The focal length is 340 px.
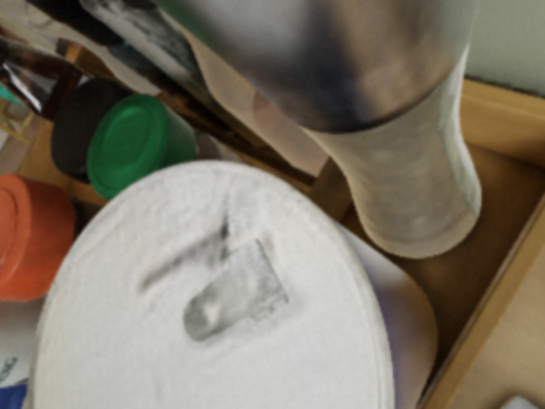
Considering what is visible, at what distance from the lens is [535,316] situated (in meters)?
0.15

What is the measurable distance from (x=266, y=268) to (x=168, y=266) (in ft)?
0.08

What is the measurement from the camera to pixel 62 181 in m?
0.34

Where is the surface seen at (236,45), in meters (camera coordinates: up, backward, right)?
(0.021, -0.050, -0.004)

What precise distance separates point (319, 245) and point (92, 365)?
57 mm

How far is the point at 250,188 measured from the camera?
0.07 meters

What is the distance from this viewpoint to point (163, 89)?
0.22m

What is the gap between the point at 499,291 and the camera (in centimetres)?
11.6

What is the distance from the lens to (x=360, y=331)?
48 mm

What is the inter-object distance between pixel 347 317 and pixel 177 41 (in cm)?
15.5

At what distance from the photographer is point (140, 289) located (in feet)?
0.24

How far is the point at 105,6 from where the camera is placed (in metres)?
0.14

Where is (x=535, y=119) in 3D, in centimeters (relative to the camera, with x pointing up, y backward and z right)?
(3.2, -13.2, 10.8)
